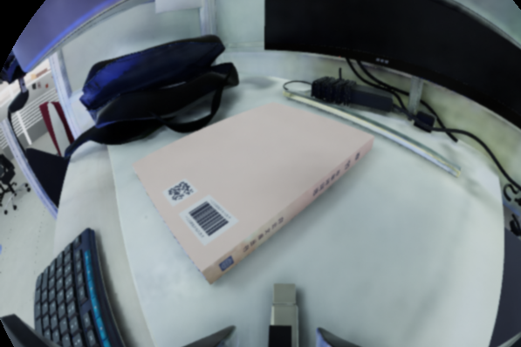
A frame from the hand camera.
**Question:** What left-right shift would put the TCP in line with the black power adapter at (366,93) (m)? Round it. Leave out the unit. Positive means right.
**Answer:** 0.14

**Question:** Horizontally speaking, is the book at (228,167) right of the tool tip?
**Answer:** no

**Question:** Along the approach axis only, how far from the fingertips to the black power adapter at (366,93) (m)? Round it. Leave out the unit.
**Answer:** 0.19

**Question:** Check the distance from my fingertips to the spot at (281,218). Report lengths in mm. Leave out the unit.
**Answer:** 76

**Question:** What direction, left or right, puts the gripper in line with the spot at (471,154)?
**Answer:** right

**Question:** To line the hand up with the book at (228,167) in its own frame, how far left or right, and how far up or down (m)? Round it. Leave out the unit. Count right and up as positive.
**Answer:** [-0.04, 0.09]

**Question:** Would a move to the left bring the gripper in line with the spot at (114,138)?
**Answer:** yes

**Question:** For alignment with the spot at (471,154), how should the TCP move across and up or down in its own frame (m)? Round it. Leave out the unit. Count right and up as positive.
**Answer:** [0.30, 0.14]

